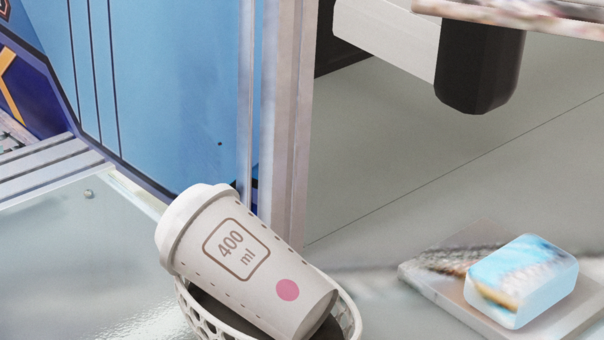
Along the viewing direction, how far away is the blue rounded block at [516, 289]?
It's about 31.0 inches away.

Along the viewing direction, how far away is the lidded cup at [234, 268]?
It's about 28.4 inches away.

Along the viewing direction, how far away is the spot at pixel [166, 100]?
It's about 35.2 inches away.

Along the viewing direction, how far away is the spot at pixel [166, 43]?
It's about 34.0 inches away.

Along the viewing direction, how far away is the spot at pixel [190, 19]?
It's about 32.5 inches away.

Along the viewing direction, how far away is the spot at pixel [477, 270]?
It's about 31.9 inches away.

